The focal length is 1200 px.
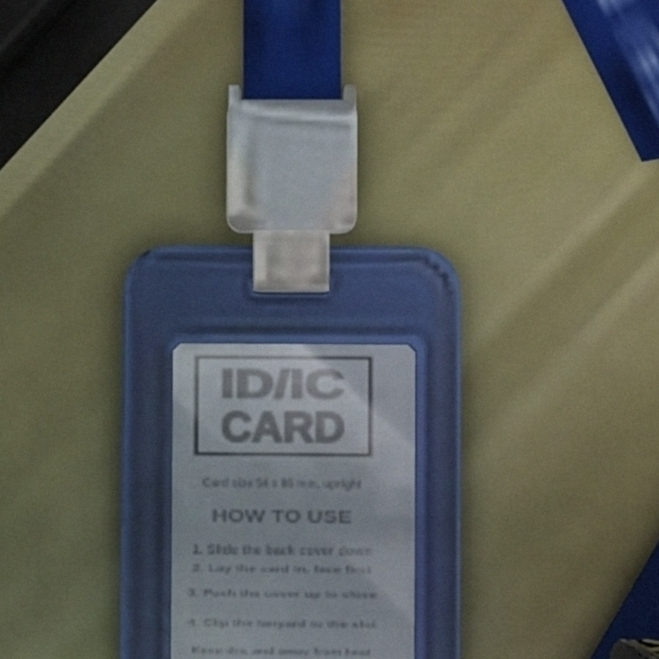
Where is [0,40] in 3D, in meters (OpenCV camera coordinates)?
(-0.184, -0.162, 0.660)

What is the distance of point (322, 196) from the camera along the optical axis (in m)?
0.241

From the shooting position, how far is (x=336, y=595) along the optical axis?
244 millimetres

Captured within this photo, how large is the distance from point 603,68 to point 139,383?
4.52 inches

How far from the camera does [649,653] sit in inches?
6.84

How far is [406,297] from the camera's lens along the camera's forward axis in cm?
24.4

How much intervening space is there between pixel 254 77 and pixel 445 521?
0.098m

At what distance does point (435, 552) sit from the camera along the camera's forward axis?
0.800 ft

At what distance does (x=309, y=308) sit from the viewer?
243 millimetres

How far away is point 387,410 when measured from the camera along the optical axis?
0.244 metres

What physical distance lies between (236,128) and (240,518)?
3.10 inches

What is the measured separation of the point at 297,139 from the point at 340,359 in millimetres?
45

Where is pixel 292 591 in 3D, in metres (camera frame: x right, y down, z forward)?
(-0.008, 0.053, 0.243)

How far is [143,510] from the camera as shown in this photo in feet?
0.794
